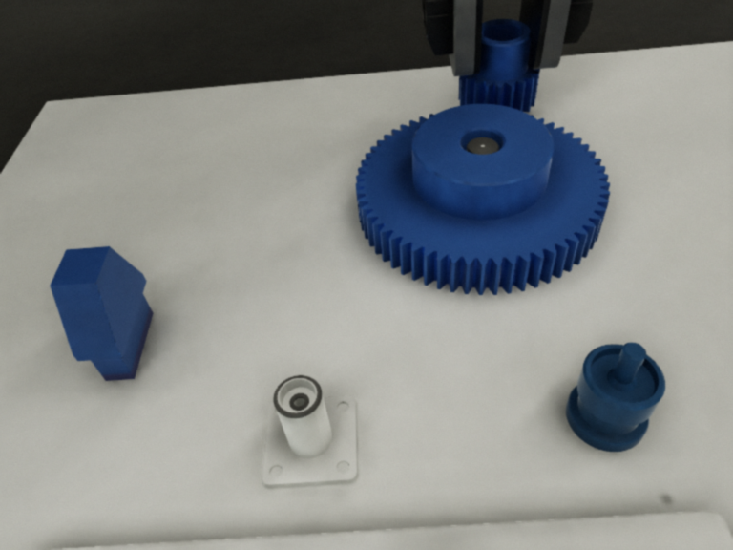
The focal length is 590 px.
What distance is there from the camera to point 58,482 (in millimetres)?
112

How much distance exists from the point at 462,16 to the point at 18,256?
0.131 m

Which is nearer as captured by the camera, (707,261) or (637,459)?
(637,459)

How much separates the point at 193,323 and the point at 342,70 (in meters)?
0.129

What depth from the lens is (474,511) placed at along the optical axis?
0.102 m

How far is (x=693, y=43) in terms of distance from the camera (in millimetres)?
217

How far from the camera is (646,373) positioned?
0.336 feet

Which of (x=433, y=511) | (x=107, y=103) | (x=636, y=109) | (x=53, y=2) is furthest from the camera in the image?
(x=53, y=2)

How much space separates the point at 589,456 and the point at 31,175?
0.174 m

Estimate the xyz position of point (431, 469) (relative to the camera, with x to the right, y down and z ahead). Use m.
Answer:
(0.012, 0.036, 0.108)

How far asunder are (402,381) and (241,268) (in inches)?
2.04

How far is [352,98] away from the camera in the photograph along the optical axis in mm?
197

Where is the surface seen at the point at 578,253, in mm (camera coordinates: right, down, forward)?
(49, -5, 136)

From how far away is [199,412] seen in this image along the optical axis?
12.0 cm

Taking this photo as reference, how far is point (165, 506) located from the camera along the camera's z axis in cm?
10.7

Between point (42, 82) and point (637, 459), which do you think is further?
point (42, 82)

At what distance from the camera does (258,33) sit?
25.0cm
